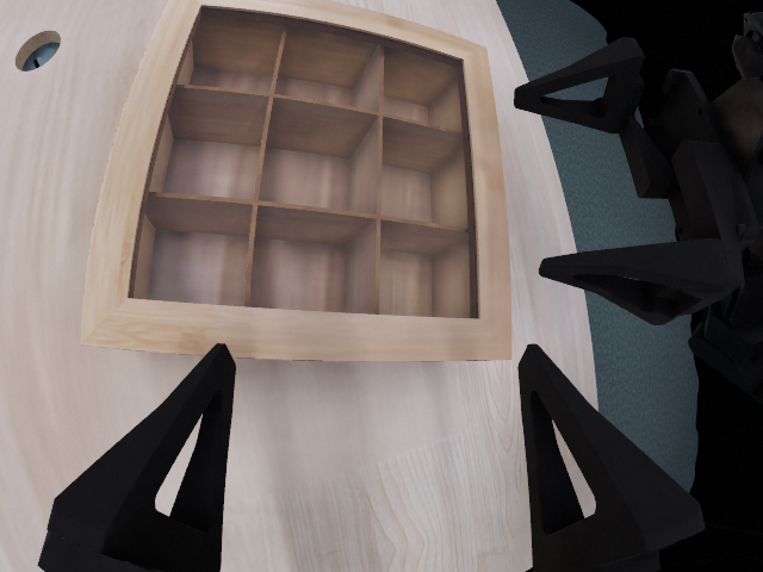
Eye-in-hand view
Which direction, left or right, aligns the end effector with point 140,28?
left
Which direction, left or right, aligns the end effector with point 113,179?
left
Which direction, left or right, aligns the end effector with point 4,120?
left
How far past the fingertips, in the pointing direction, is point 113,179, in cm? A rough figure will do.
about 8 centimetres
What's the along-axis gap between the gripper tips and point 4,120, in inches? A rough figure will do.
about 6 inches
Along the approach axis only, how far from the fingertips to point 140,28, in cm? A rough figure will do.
about 26 centimetres
